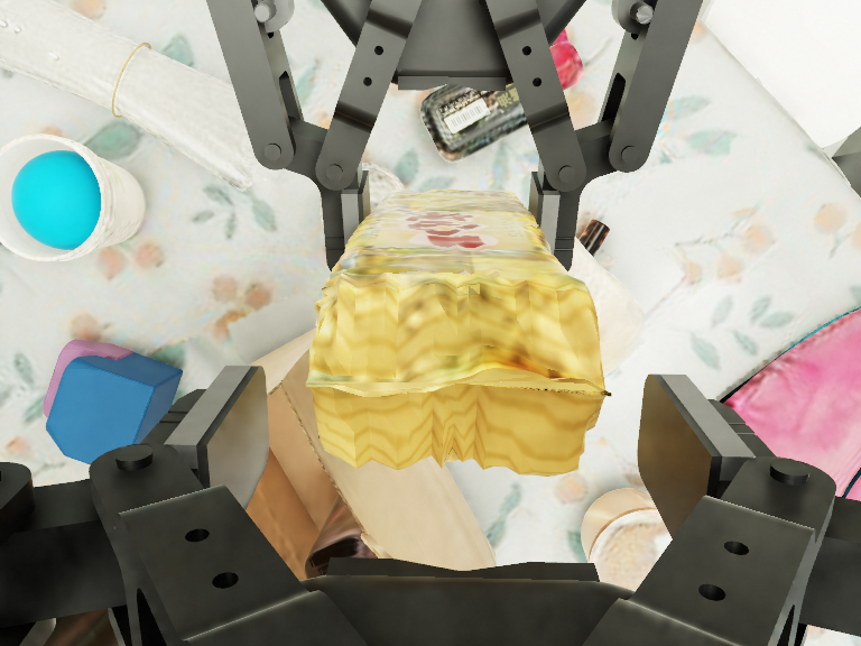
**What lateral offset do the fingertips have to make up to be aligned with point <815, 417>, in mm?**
Right 247 mm

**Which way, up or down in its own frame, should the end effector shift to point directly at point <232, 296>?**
Down

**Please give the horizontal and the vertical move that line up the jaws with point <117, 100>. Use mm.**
Left 211 mm / up 54 mm

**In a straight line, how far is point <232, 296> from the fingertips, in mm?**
402 mm

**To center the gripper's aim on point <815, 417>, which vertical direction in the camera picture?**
Down

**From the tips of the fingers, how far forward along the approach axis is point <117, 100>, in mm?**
354 mm

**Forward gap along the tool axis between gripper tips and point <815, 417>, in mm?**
320 mm

